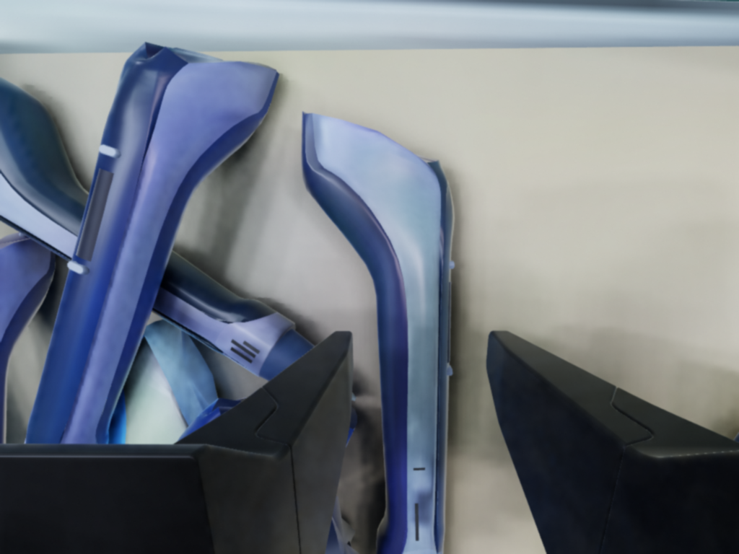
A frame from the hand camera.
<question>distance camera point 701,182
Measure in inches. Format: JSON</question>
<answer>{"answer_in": 5.6}</answer>
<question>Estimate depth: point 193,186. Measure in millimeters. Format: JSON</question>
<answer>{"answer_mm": 144}</answer>
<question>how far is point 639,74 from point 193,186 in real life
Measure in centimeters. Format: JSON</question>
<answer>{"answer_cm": 14.5}</answer>
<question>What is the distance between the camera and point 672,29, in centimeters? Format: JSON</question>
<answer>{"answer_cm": 14.4}</answer>
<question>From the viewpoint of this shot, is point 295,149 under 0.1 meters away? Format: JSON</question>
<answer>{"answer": false}</answer>
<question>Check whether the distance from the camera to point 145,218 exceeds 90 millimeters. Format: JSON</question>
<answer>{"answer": true}</answer>
